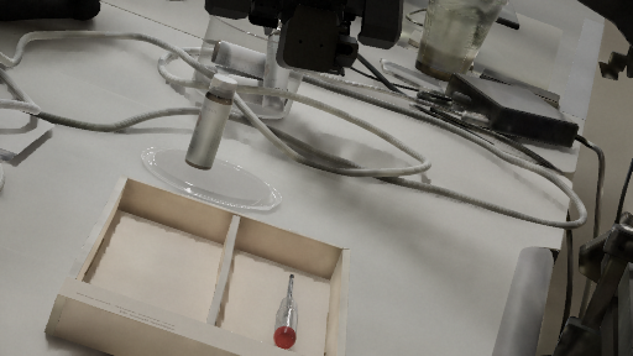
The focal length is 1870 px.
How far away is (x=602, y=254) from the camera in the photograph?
1.81 m

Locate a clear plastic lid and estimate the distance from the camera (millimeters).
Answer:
(239, 188), 1531 millimeters

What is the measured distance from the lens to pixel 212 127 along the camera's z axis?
1531mm

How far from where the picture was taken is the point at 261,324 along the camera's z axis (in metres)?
1.26

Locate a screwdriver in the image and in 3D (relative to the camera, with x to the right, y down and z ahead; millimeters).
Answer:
[287,338], at (-19, 105, 1218)

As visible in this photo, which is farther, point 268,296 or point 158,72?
point 158,72

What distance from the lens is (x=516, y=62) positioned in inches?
101.07

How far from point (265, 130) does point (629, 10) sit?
0.42 meters

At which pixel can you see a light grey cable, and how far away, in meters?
(296, 142), 1.721 meters

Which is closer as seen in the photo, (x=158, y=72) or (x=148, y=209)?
(x=148, y=209)

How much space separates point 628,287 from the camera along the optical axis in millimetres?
1538

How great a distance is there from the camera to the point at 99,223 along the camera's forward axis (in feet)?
4.15

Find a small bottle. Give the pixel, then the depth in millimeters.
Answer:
(212, 122), 1530 millimeters

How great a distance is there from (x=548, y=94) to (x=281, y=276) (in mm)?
1047

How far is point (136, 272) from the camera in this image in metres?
1.27

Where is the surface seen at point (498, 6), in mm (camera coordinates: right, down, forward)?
(220, -207, 2250)

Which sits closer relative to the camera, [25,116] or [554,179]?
[25,116]

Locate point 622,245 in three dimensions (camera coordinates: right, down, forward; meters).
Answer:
(0.256, 0.056, 1.562)

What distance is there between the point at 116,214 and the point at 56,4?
0.56 m

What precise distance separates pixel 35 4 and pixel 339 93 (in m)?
0.35

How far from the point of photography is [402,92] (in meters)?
2.10
